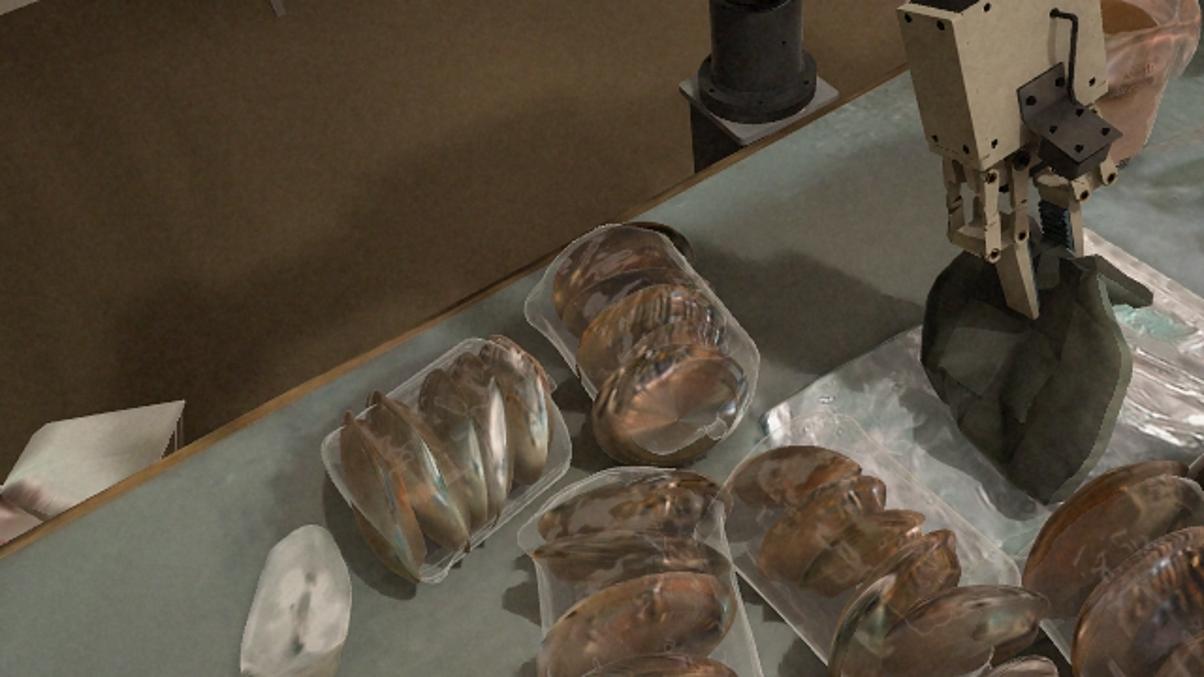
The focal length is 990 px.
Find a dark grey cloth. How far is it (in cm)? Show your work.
Position in the image: (1035, 410)
Edge pixels: (929, 291), (1119, 410)
Size in pixels = sqrt((1119 - 929)**2 + (410 - 291)**2) = 224 px
Physical size ~ 13.3 cm
Depth = focal length * physical size / size in pixels = 990 * 13.3 / 224 = 58.8 cm
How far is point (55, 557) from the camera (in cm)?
66.3
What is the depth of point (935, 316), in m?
0.61
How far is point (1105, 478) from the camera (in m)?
0.48
